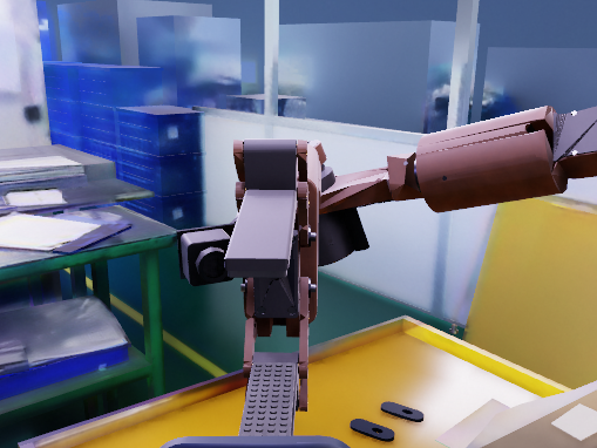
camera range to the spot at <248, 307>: 31.8cm
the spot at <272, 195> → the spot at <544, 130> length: 23.6cm
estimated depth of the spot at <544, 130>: 42.1cm
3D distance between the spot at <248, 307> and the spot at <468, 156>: 20.3cm
